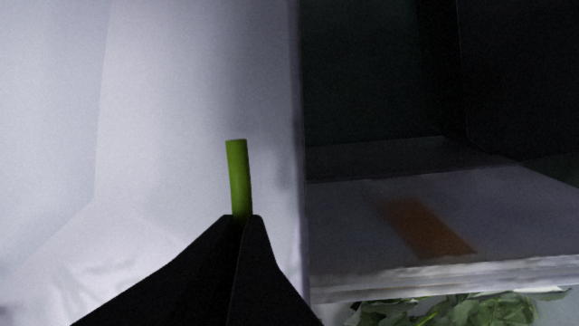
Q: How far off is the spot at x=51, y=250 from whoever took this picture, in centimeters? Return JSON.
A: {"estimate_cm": 15.0}
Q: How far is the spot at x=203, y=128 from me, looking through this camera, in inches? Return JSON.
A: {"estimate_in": 5.5}
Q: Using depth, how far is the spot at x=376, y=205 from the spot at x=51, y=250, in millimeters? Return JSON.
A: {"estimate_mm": 431}
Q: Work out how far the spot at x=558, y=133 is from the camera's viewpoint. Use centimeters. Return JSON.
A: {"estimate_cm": 71.0}
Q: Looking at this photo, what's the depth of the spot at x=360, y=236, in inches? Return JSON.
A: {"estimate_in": 17.1}
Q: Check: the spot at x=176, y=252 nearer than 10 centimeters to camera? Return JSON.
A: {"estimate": false}
